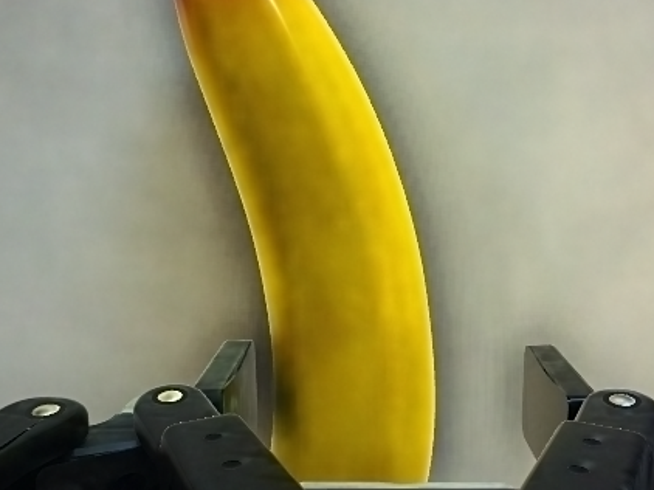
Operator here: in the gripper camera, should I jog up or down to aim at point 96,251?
Head up to aim at point 96,251.
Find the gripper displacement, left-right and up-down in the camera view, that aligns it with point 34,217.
Jog 8.7 centimetres to the left and 3.7 centimetres up.
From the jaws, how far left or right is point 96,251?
Roughly 7.2 centimetres to the left for point 96,251.
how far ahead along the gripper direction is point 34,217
Close to 1.3 centimetres.
